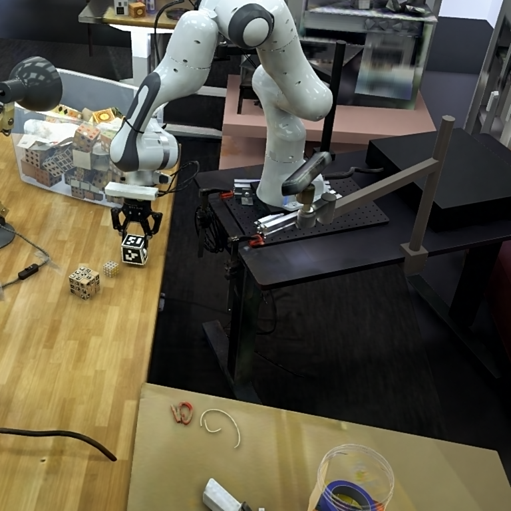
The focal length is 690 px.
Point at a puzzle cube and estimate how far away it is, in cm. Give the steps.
Pixel: (87, 285)
Endpoints: (72, 293), (97, 272)
Apparent size = sqrt((97 - 72)**2 + (293 - 272)**2) = 33 px
Real size ~ 8.9 cm
Distance = focal length * real size / apparent size = 690 * 8.9 / 33 = 186.1 cm
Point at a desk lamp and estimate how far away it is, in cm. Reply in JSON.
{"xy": [32, 78], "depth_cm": 187.1}
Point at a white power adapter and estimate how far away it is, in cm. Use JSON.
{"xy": [221, 500], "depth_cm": 131.8}
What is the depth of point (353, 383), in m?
2.638
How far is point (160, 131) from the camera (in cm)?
178.1
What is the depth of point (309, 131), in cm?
356.2
